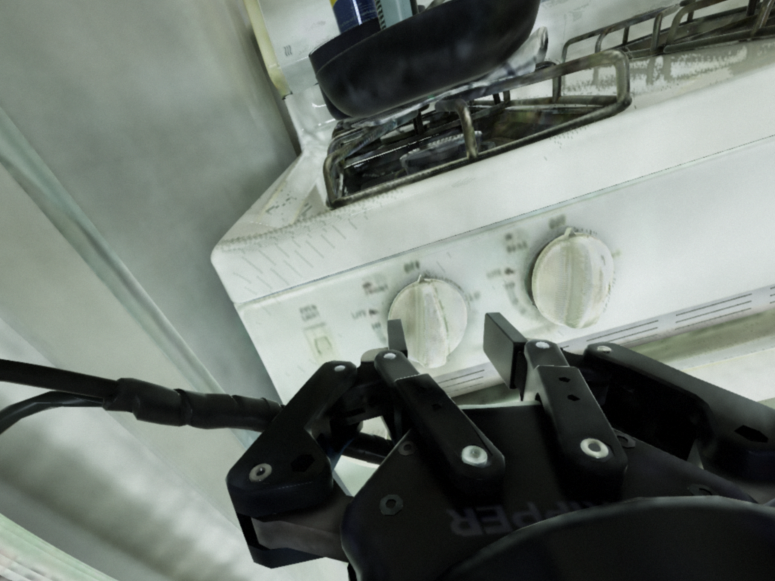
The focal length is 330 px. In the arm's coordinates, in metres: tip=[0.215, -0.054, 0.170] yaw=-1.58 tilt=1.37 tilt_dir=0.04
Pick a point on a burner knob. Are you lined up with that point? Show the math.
Burner knob: at (428, 310)
Where the gripper would land if lowered vertically: (463, 427)
Error right in the image ≈ -0.002 m
Error up in the image ≈ 0.018 m
Image right, in the arm's axes = (cos(yaw), sin(yaw)) = (cos(-1.58), sin(-1.58)) = (-0.009, -1.000)
Image up, in the arm's axes = (-sin(yaw), cos(yaw)) = (1.000, -0.009)
Move = error right * image right + error up * image up = -0.002 * (-0.009, -1.000) + 0.018 * (1.000, -0.009) = (0.018, 0.002) m
Goal = tip + move = (0.215, -0.054) + (0.018, 0.002) = (0.233, -0.052) m
Distance to move = sqrt(0.018^2 + 0.002^2) = 0.018 m
Lined up (within 0.02 m)? 0.018 < 0.02, so yes
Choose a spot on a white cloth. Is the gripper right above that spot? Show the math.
White cloth: at (509, 66)
Where the gripper would land if lowered vertically: (463, 427)
Error right in the image ≈ 0.110 m
Error up in the image ≈ 0.198 m
Image right, in the arm's axes = (cos(yaw), sin(yaw)) = (cos(-1.58), sin(-1.58)) = (-0.009, -1.000)
Image up, in the arm's axes = (-sin(yaw), cos(yaw)) = (1.000, -0.009)
Move = error right * image right + error up * image up = 0.110 * (-0.009, -1.000) + 0.198 * (1.000, -0.009) = (0.197, -0.112) m
Goal = tip + move = (0.215, -0.054) + (0.197, -0.112) = (0.412, -0.166) m
Distance to move = sqrt(0.197^2 + (-0.112)^2) = 0.227 m
Lined up (within 0.02 m)? 0.227 >= 0.02, so no
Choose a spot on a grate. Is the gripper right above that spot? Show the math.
Grate: at (363, 139)
Where the gripper would land if lowered vertically: (463, 427)
Error right in the image ≈ -0.015 m
Error up in the image ≈ 0.147 m
Image right, in the arm's axes = (cos(yaw), sin(yaw)) = (cos(-1.58), sin(-1.58)) = (-0.009, -1.000)
Image up, in the arm's axes = (-sin(yaw), cos(yaw)) = (1.000, -0.009)
Move = error right * image right + error up * image up = -0.015 * (-0.009, -1.000) + 0.147 * (1.000, -0.009) = (0.147, 0.014) m
Goal = tip + move = (0.215, -0.054) + (0.147, 0.014) = (0.362, -0.040) m
Distance to move = sqrt(0.147^2 + 0.014^2) = 0.148 m
Lined up (within 0.02 m)? 0.148 >= 0.02, so no
